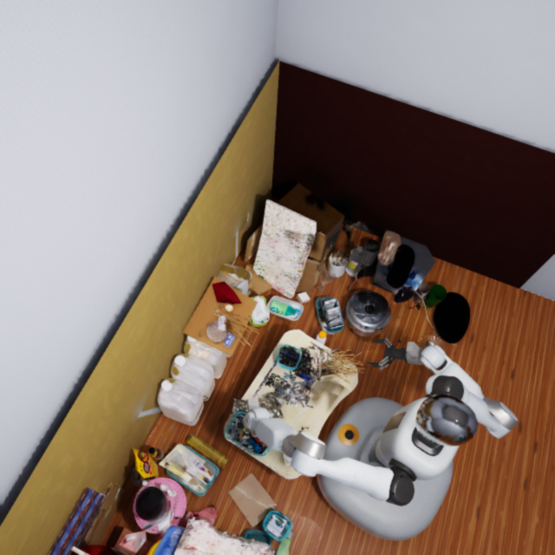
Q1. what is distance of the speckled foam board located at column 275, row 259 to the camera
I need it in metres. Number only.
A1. 2.91

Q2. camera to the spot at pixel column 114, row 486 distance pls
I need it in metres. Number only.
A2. 2.33

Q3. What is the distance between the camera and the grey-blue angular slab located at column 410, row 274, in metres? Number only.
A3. 3.05

